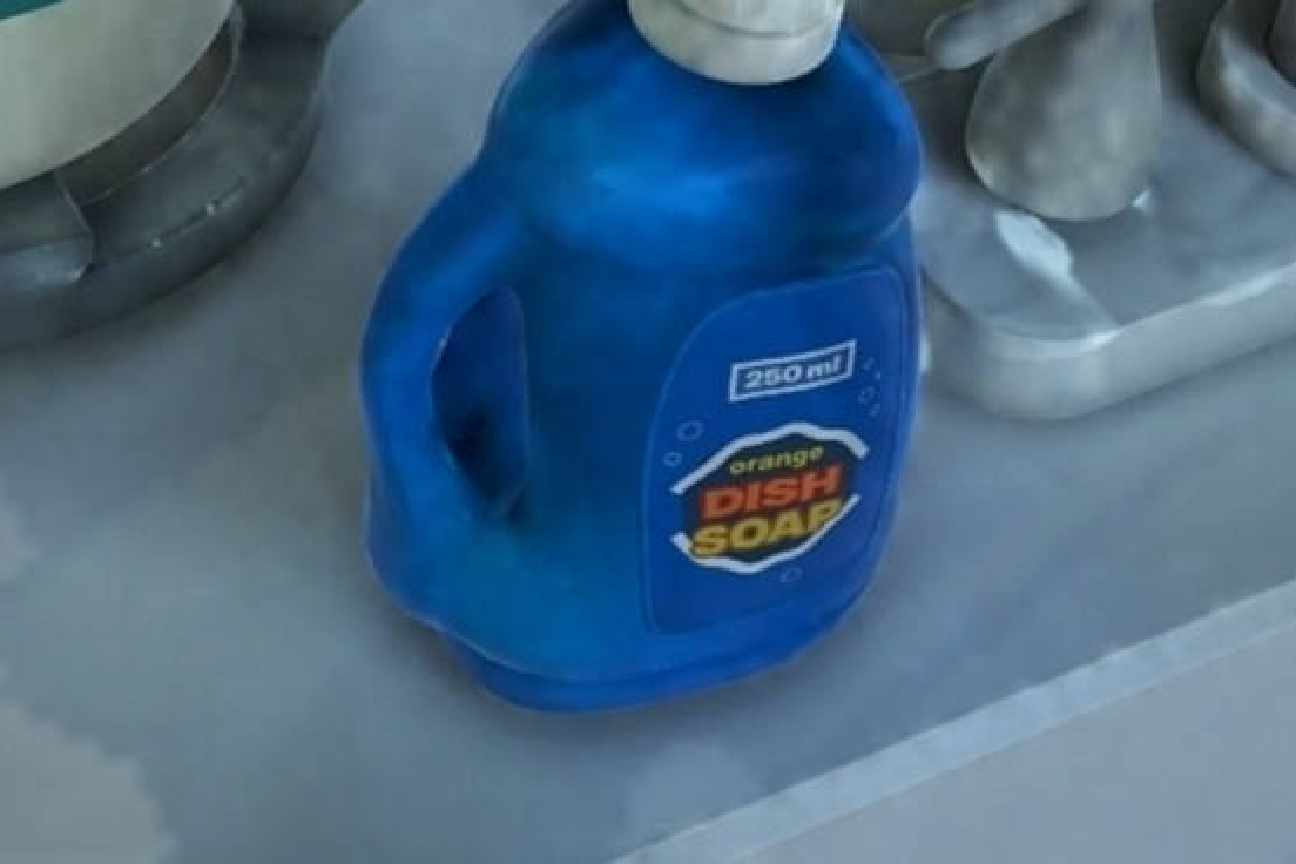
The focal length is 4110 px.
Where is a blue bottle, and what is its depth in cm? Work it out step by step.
Location: (630, 416)
Edge pixels: (371, 300), (915, 402)
Size in the image = sqrt((915 - 371)**2 + (402 - 300)**2) = 553 px
Actual size ~ 7.3 cm
Distance = focal length * actual size / size in the image = 4110 * 7.3 / 553 = 54.3 cm
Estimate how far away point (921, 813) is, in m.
0.570
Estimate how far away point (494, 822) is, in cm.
53.1
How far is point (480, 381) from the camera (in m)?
0.526
